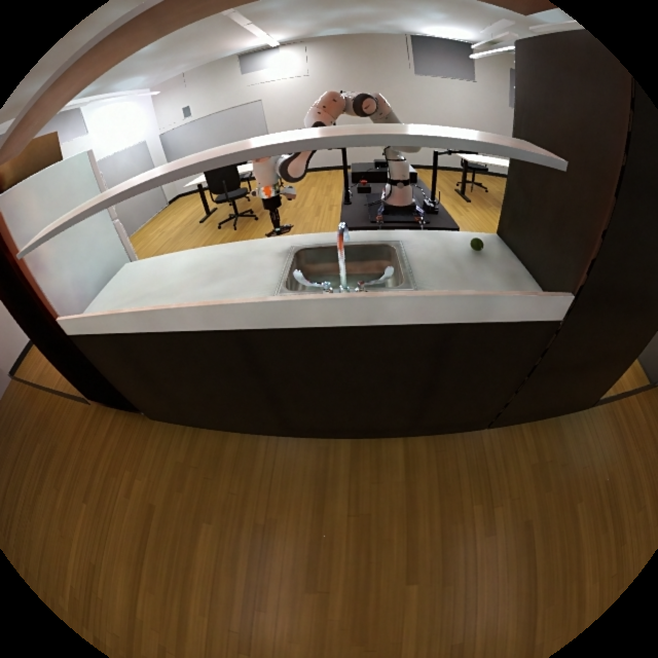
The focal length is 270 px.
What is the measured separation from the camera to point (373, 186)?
66.84 inches

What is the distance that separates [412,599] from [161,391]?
1577 mm

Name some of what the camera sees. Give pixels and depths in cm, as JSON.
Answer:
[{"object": "faucet spout", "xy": [340, 232], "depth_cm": 69.1}]

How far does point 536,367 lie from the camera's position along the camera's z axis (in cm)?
87.7

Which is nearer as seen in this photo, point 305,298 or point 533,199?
point 305,298

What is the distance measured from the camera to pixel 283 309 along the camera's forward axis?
0.745m

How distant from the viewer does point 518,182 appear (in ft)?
2.740

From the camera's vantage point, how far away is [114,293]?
111.1cm

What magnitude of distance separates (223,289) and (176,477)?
116.4 centimetres

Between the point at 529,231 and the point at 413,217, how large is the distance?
1.932ft

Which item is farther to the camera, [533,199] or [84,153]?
[84,153]

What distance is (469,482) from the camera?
3.640 ft

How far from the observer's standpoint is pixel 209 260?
3.824 feet

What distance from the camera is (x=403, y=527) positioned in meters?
1.011

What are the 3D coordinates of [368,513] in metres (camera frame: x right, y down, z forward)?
(0.189, 0.882, 1.087)

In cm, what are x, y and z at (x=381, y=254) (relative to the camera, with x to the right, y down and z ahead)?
(22.6, -31.8, 111.7)

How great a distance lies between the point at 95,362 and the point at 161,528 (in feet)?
3.240

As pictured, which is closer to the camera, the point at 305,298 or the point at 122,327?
the point at 305,298
